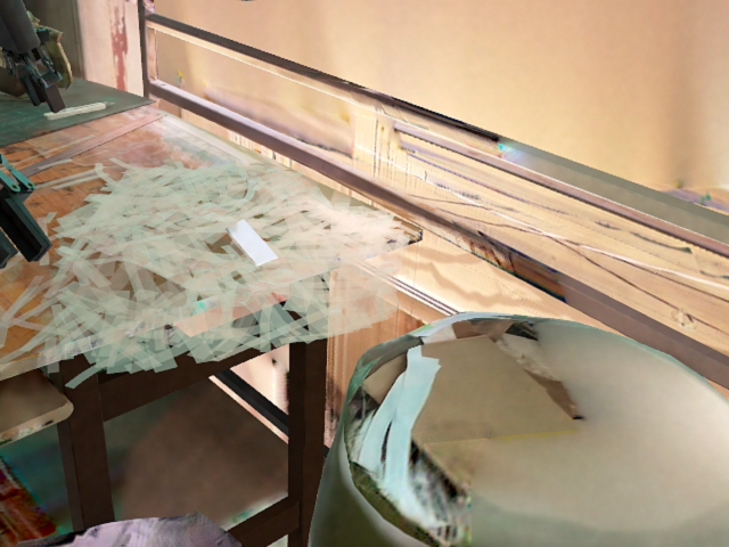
Give the depth of the white cutter knife at (92, 107) relative to the camera. (in m) Tell me briefly. -> 1.567 metres.
Range to the spot at pixel (563, 334) (m)? Answer in a sentence. -> The camera is 0.950 metres from the spot at pixel (563, 334).
Distance of the white strip at (246, 233) relative to the spot at pixel (533, 394) (m)? Tell me briefly. -> 0.443 metres or so.
is the spot at pixel (310, 491) behind the white strip at (246, 233) depth-wise -> Yes
Depth-wise, which is further back, the spot at pixel (703, 538) or the spot at pixel (17, 89)? Answer in a sentence. -> The spot at pixel (17, 89) is more distant.
